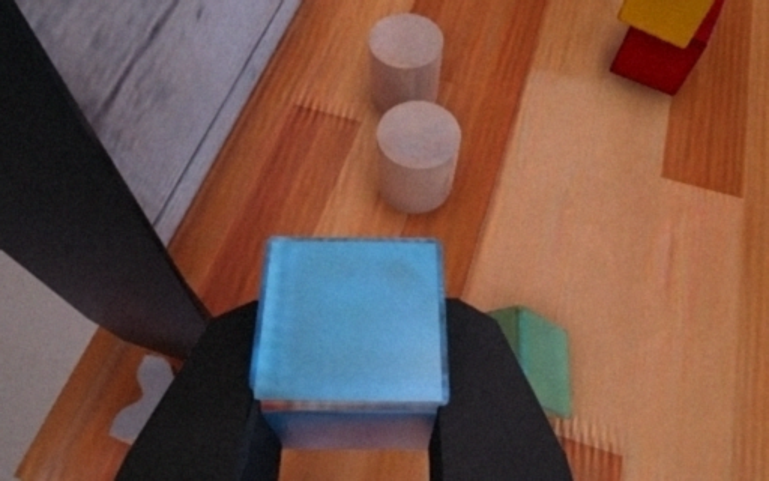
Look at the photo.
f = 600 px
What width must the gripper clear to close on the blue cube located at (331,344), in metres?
approximately 0.030 metres

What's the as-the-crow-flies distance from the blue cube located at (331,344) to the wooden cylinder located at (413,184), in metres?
approximately 0.123 metres

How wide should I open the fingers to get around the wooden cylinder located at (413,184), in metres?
approximately 0.028 metres

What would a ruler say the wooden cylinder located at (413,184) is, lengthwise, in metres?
approximately 0.041 metres

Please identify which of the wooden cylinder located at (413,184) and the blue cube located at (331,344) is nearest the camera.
the blue cube

